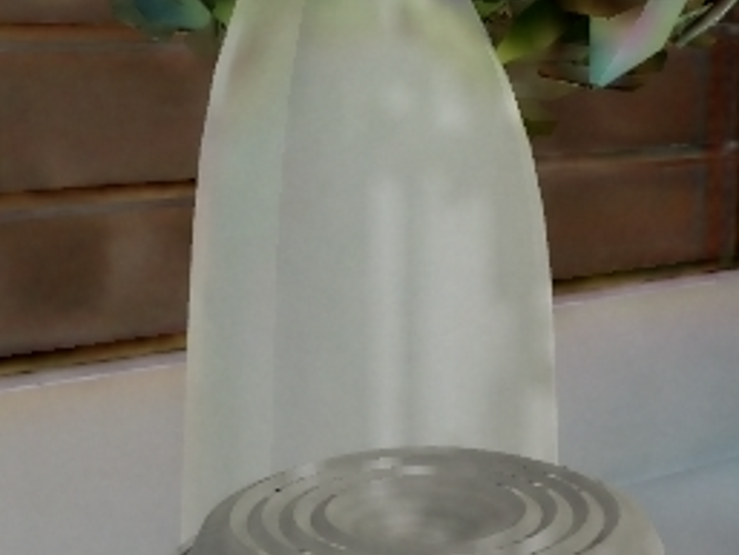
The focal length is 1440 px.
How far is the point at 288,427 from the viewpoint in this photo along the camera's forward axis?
0.828ft

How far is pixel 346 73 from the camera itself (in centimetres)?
24.6

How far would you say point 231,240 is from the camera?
25.6 centimetres

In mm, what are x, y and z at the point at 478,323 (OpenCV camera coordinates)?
(19, 8, 252)

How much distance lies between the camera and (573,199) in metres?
0.670

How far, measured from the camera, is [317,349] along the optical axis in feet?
0.817

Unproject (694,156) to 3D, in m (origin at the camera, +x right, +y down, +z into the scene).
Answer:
(0.165, -0.061, 0.716)

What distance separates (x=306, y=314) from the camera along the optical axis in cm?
24.9

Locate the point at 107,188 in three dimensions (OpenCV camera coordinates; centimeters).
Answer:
(-9.8, -3.4, 55.0)

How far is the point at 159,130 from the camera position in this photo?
1.813 feet

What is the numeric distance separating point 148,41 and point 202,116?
35 mm

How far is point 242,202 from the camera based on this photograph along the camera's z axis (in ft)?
0.833

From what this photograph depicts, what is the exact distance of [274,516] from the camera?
10.6cm
